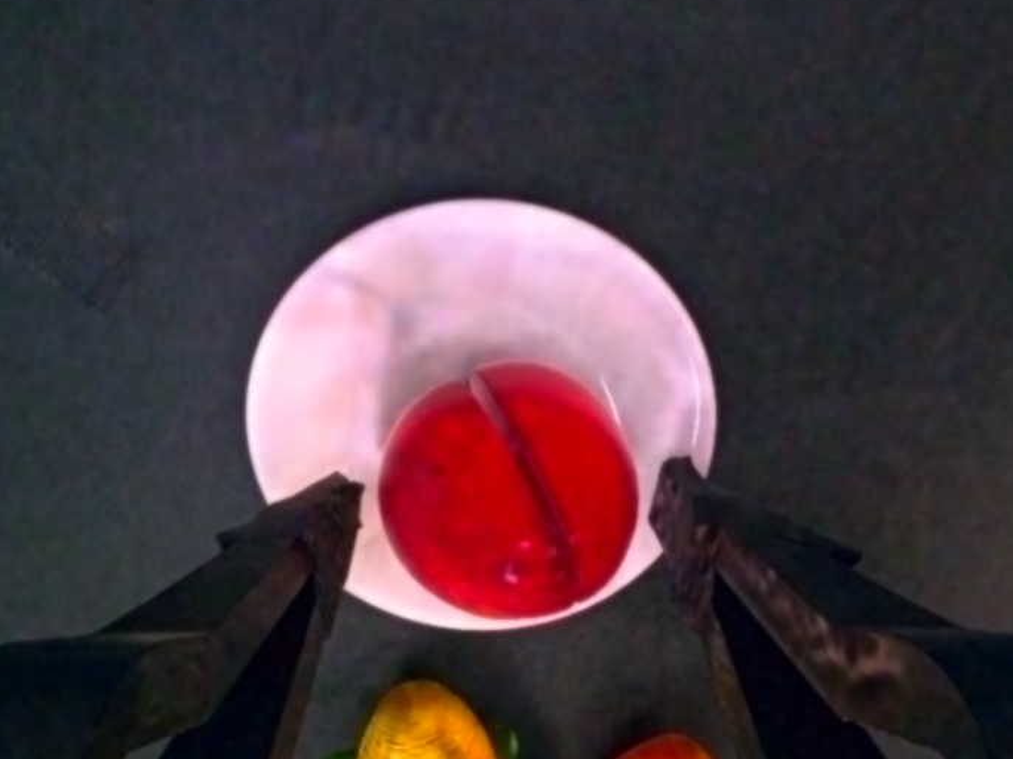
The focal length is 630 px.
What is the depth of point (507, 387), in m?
0.110
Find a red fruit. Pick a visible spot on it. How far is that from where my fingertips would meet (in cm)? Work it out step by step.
Where the fingertips would meet: at (506, 488), depth ≈ 13.2 cm
Red fruit: at (497, 562), depth ≈ 9.7 cm
Ahead = object depth - fingertip depth = 9.7 - 13.2 = -3.5 cm
Right of the fingertips ≈ -0.3 cm
Down from the fingertips ≈ 0.7 cm
Distance = √(ahead² + right² + down²) = √((-3.5)² + (-0.3)² + 0.7²) = 3.6 cm
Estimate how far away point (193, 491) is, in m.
0.152
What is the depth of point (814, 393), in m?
0.142
